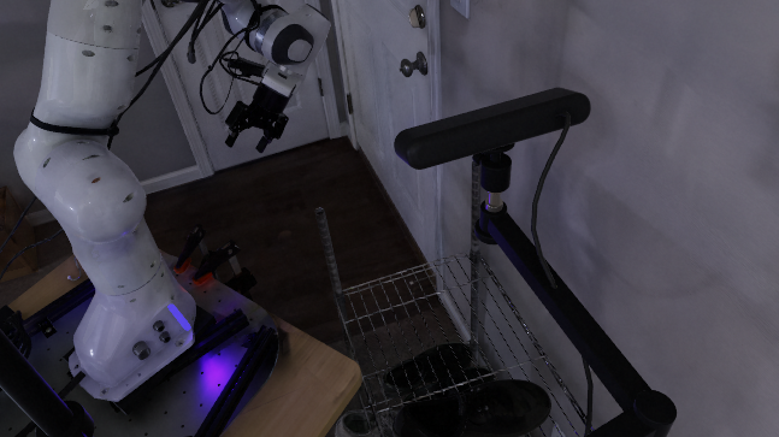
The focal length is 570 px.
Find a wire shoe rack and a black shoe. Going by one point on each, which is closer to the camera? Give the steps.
Wire shoe rack: at (341, 309), depth: about 148.4 cm
Black shoe: at (509, 406), depth: about 110.2 cm
Depths: 110.2 < 148.4
Closer to the camera: black shoe
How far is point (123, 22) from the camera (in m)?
0.694
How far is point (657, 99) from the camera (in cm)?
74.5
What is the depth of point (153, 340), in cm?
91.9
